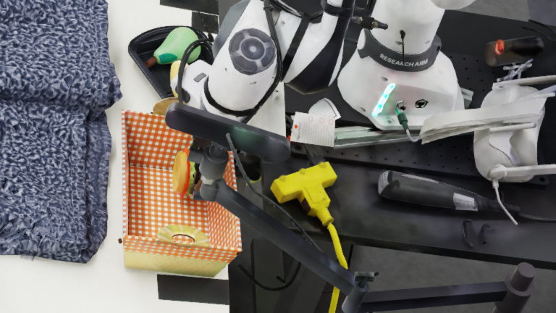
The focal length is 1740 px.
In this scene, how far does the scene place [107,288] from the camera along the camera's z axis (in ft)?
8.623

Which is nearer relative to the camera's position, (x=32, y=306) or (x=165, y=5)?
(x=32, y=306)

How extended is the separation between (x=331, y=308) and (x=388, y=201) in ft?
0.654

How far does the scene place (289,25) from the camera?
254.4 cm

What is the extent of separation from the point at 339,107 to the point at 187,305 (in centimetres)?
48.5

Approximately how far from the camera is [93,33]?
2.893 m

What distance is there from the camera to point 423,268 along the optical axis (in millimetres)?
3913

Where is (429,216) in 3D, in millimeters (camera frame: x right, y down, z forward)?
(250, 100, 2873)

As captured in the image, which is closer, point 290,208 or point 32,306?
point 32,306

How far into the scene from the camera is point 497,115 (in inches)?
113.04

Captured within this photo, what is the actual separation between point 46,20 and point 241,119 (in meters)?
0.501

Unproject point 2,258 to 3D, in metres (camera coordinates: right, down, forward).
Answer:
(-0.413, 0.153, 2.616)

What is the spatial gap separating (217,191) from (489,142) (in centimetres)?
62.7

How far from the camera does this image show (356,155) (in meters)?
2.917

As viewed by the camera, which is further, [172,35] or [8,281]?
[172,35]

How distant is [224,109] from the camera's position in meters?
2.528

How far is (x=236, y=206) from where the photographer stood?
7.779 ft
